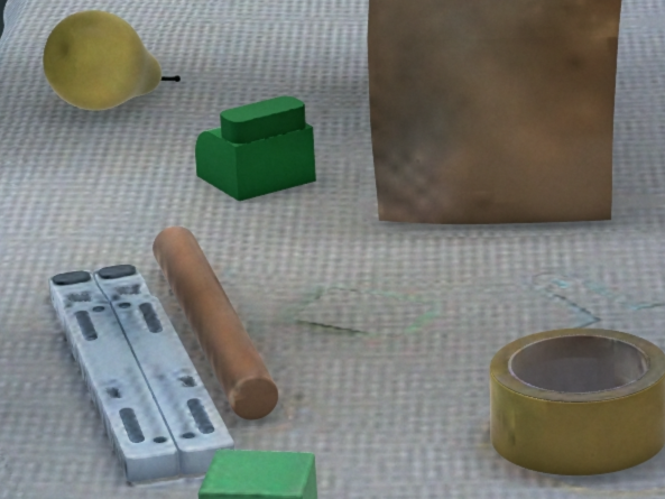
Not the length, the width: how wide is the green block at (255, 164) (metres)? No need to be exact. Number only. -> 0.1
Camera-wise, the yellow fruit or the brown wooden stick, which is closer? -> brown wooden stick
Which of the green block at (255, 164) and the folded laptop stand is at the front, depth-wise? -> folded laptop stand
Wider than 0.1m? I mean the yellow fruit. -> no
